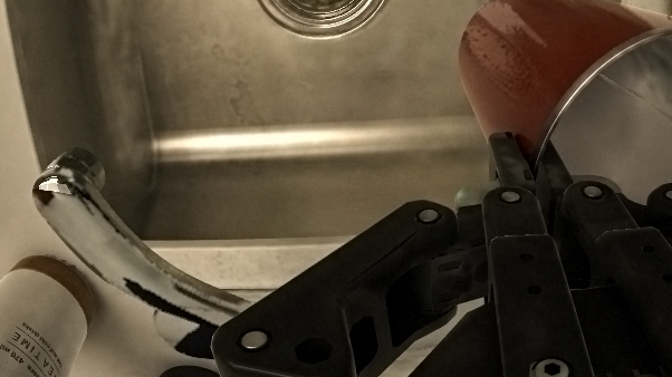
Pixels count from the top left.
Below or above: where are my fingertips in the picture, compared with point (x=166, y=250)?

above

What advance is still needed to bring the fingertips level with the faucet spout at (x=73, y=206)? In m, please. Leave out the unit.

0.006

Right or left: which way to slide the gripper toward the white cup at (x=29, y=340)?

left

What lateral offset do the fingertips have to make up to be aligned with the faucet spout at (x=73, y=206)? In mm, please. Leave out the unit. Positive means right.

-153

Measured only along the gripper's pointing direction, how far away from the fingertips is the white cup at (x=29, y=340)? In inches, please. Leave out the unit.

2.3

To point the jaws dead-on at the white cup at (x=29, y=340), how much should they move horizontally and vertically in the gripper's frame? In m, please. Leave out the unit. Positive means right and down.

(-0.258, 0.155)

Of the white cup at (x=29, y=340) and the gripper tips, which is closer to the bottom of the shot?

the white cup at (x=29, y=340)

